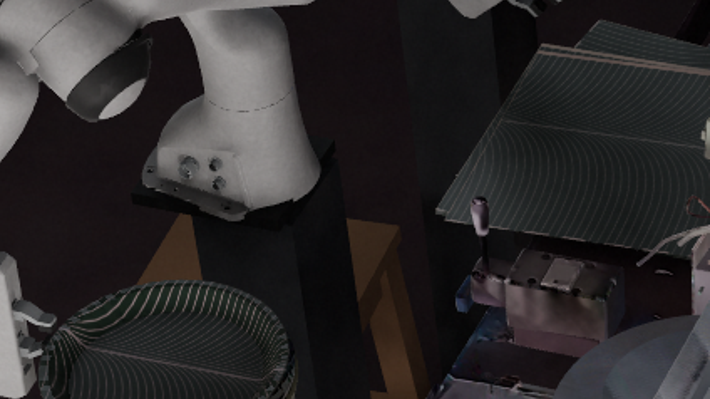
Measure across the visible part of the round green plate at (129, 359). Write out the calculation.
Actual size ~ 29.4 cm
Opposite edges: (38, 362), (287, 362)
Size in pixels = 287 - 38 = 249 px
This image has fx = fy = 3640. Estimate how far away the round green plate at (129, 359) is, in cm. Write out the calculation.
Distance from the camera = focal length * actual size / size in pixels = 3640 * 29.4 / 249 = 429.8 cm
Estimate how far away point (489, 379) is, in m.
4.229
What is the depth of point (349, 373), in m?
4.713
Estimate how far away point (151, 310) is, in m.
4.325
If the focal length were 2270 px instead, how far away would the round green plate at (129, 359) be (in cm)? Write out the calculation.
Distance from the camera = focal length * actual size / size in pixels = 2270 * 29.4 / 249 = 268.0 cm
